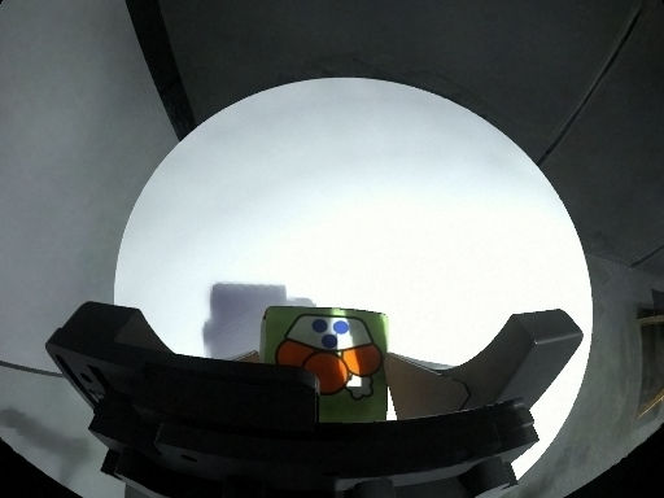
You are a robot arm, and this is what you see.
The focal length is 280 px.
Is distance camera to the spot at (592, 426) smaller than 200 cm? Yes.
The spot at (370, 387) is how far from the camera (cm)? 15.3 cm.
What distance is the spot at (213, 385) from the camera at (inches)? 1.5 in.
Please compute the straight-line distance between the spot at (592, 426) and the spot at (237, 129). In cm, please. 210.3 cm.
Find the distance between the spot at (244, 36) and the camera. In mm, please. 700 mm.
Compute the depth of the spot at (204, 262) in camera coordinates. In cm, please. 43.1 cm.
